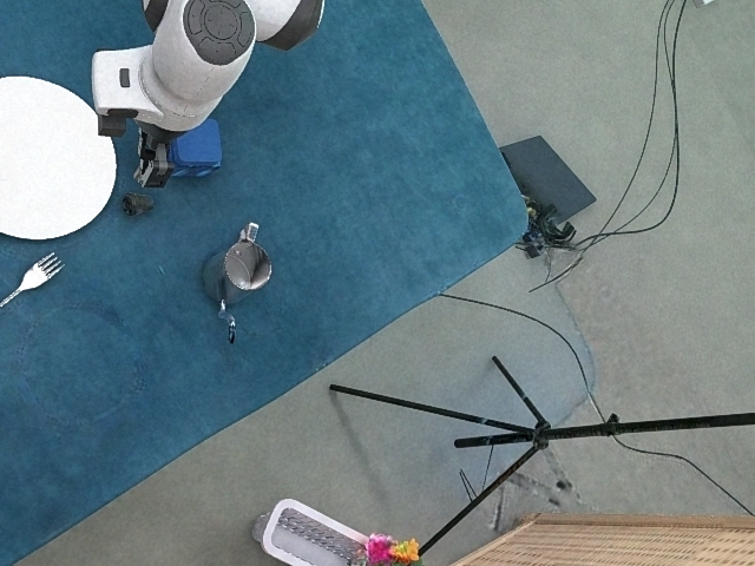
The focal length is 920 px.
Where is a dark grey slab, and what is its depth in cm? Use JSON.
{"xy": [551, 188], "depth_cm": 252.7}
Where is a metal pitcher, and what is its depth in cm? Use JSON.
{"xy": [254, 263], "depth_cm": 123.7}
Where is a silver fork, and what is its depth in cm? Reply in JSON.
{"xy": [28, 280], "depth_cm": 110.8}
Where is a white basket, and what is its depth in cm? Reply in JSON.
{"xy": [281, 538], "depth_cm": 197.1}
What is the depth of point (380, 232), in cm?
138.5
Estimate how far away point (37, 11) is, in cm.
119.3
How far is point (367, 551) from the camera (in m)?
1.85
